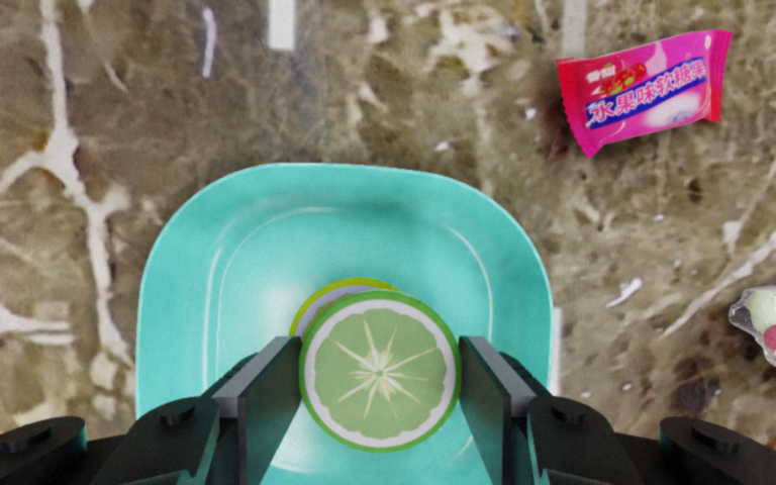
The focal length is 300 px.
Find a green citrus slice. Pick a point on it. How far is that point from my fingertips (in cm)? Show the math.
Where the fingertips would meet: pixel (379, 372), depth: about 9.2 cm
Green citrus slice: pixel (395, 364), depth: about 9.2 cm
Ahead = object depth - fingertip depth = 9.2 - 9.2 = 0.0 cm
Right of the fingertips: about 0.5 cm
Down from the fingertips: about -0.2 cm
Distance = sqrt(ahead^2 + right^2 + down^2) = sqrt(0.0^2 + 0.5^2 + (-0.2)^2) = 0.5 cm
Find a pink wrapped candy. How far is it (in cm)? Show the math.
Location: (639, 99)
Edge pixels: (564, 110), (723, 77)
Size in pixels = sqrt((723 - 564)^2 + (110 - 77)^2) = 162 px
Real size: about 6.1 cm
Depth = focal length * real size / size in pixels = 300 * 6.1 / 162 = 11.3 cm
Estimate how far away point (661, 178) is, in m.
0.118
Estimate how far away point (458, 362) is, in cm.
9.1
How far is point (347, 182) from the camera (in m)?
0.106
